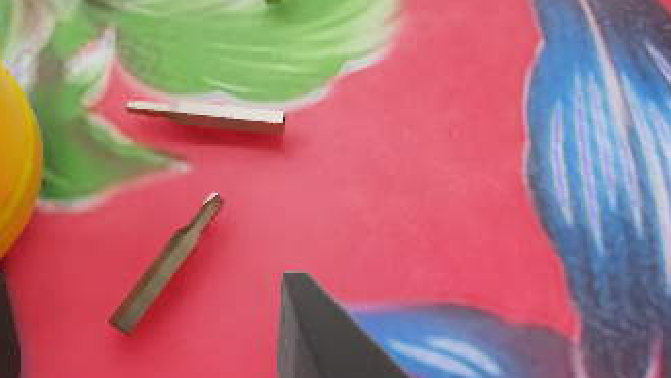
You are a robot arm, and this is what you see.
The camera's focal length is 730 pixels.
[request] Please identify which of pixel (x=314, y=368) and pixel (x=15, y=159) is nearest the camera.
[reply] Pixel (x=314, y=368) is closer.
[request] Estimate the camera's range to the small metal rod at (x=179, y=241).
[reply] 4.4 inches from the camera.
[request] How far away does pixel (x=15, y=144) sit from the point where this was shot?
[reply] Close to 4.1 inches.
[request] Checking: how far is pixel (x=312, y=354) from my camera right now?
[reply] Close to 2.3 inches.
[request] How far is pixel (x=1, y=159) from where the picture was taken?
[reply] It's roughly 3.9 inches from the lens.
